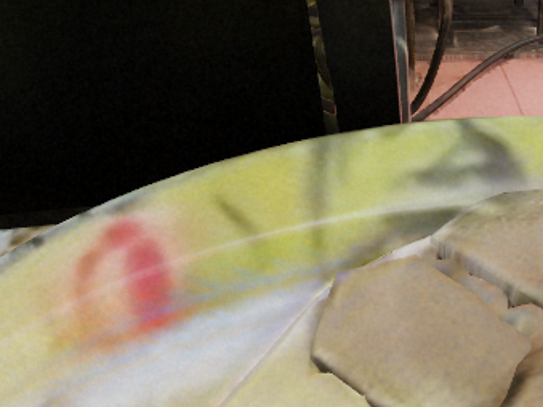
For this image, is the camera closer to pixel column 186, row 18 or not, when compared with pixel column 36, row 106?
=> Yes
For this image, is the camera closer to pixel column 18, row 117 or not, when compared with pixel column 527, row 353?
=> No
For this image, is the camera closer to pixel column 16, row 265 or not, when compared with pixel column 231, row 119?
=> Yes
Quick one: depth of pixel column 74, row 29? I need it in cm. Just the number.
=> 14.8
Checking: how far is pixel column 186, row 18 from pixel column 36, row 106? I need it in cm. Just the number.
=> 6.8
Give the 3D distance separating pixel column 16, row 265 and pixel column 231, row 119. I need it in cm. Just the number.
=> 8.0
